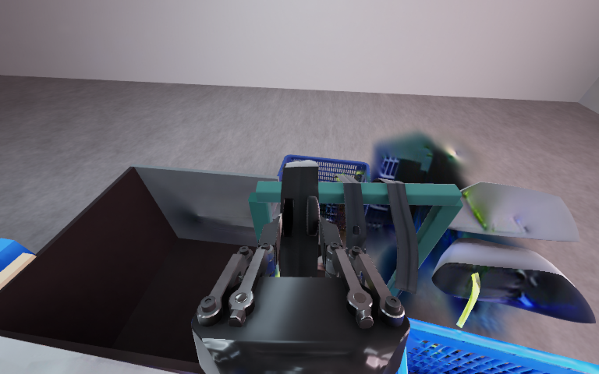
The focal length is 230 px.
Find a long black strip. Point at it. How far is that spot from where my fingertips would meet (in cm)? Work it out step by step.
Where the fingertips would meet: pixel (300, 215), depth: about 21.1 cm
Long black strip: pixel (405, 235), depth: about 35.7 cm
Forward = object depth - fingertip depth = 35.7 - 21.1 = 14.6 cm
Right of the fingertips: about 16.4 cm
Down from the fingertips: about 5.0 cm
Distance = sqrt(forward^2 + right^2 + down^2) = sqrt(14.6^2 + 16.4^2 + 5.0^2) = 22.5 cm
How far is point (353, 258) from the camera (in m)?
0.137
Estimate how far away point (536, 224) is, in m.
1.094
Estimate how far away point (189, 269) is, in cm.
112.4
